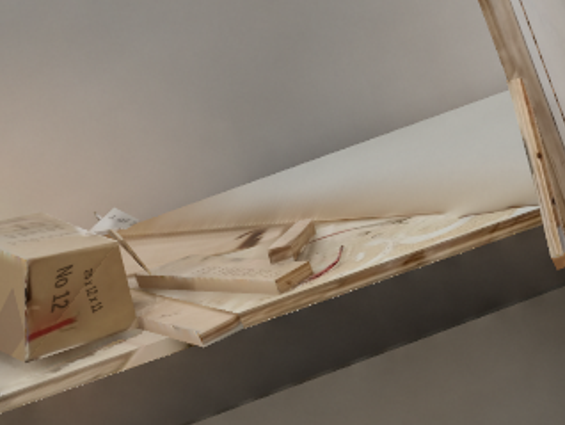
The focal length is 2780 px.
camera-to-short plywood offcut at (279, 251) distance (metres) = 3.07
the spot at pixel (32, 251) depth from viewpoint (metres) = 3.10
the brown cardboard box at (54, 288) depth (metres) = 3.08
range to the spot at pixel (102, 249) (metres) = 3.09
